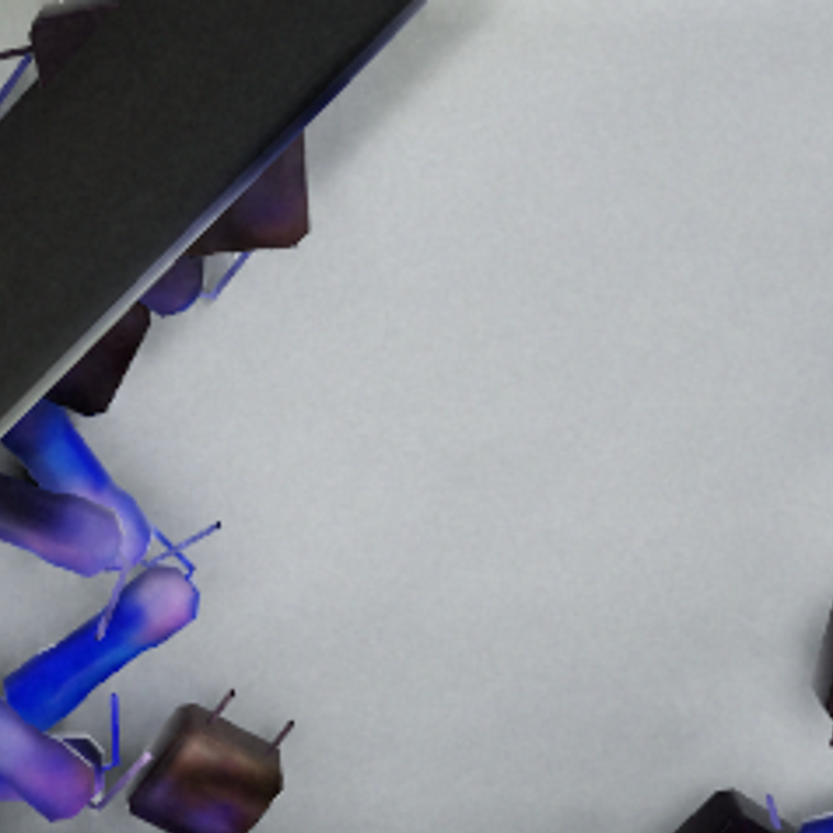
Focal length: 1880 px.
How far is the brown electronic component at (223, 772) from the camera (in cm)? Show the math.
Actual span ≈ 1.1 cm
Edge pixels: (154, 738), (275, 799)
Span in pixels = √((275 − 154)² + (799 − 738)²) = 136 px
Distance = focal length × actual span ÷ span in pixels = 1880 × 1.1 ÷ 136 = 15.2 cm
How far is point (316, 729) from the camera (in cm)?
15.0
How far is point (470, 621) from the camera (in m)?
0.146
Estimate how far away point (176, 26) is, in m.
0.102
